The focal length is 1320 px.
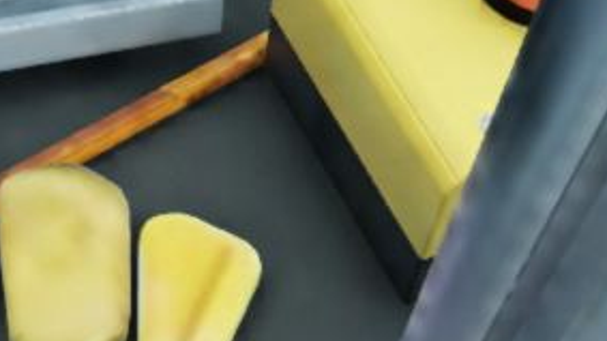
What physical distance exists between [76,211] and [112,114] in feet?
0.114

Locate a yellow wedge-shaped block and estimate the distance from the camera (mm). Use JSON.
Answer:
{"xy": [187, 254], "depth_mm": 282}

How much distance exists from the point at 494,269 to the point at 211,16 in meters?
0.176

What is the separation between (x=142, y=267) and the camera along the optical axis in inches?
11.08

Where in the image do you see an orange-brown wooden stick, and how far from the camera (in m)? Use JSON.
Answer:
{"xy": [219, 67], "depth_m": 0.317}

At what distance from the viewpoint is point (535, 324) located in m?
0.158

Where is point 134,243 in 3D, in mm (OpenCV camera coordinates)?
(-37, 16, 294)

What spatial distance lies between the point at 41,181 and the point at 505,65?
3.91 inches

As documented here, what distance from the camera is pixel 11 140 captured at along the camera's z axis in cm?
30.6

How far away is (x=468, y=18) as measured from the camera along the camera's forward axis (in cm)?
26.8

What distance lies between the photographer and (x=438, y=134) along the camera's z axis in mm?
254

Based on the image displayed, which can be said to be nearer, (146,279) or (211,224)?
(146,279)

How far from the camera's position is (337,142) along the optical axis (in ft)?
0.965

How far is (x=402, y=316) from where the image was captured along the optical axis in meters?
0.291

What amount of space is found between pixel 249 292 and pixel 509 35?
7.7cm

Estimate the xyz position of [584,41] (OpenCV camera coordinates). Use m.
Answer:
(0.023, -0.011, 0.108)

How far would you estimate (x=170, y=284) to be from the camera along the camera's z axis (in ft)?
0.911

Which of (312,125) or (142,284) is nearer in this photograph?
(142,284)
